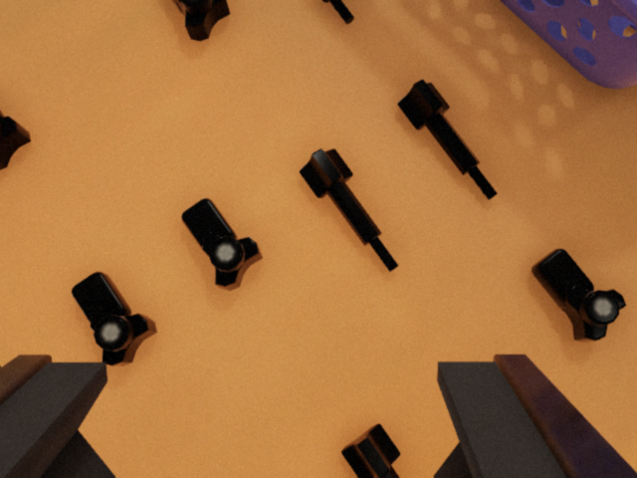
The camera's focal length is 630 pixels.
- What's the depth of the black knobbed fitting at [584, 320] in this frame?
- About 19.5 centimetres.
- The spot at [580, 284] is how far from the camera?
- It's about 20.0 centimetres away.
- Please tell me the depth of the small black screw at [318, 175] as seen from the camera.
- The small black screw at [318, 175] sits about 21.1 centimetres away.
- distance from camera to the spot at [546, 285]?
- Estimated at 20.3 centimetres.
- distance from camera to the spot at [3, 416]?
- Around 6.9 centimetres.
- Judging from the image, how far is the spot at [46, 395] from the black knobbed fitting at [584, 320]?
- roughly 16.7 centimetres
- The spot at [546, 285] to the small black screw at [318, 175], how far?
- Straight line: 8.3 centimetres.
